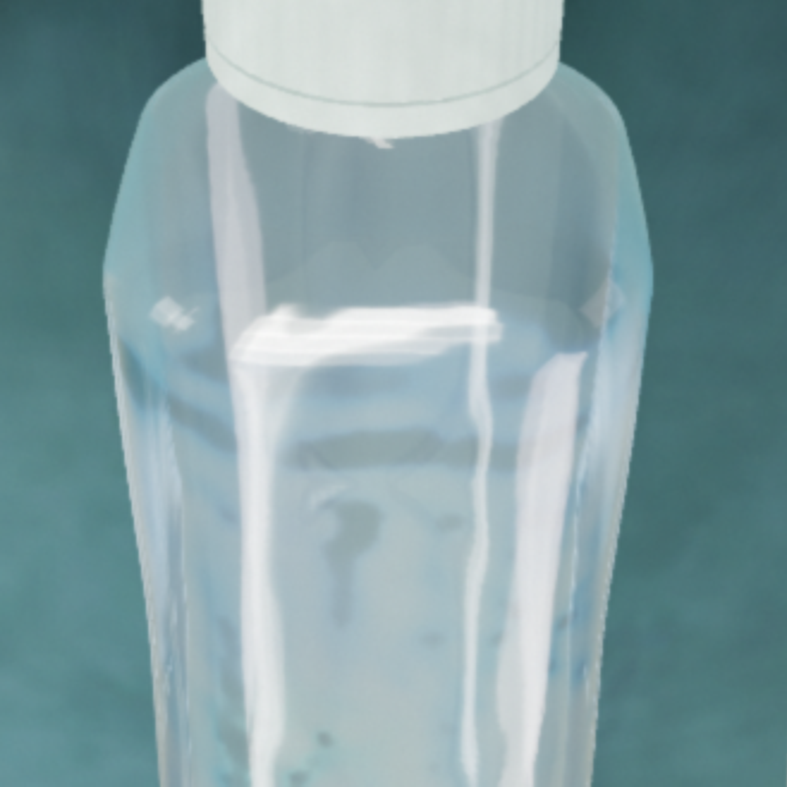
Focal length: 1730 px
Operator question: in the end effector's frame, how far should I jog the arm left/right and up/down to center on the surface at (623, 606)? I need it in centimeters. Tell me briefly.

Shift 3.3 centimeters to the right and 2.4 centimeters down.

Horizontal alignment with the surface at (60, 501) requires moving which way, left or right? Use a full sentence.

To bring the tool in line with the surface at (60, 501), nudge it left.

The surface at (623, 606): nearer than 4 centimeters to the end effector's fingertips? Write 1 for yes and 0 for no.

0

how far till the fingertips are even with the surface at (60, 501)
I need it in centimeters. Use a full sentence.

The approach depth from the fingertips to the surface at (60, 501) is about 7.8 centimeters.

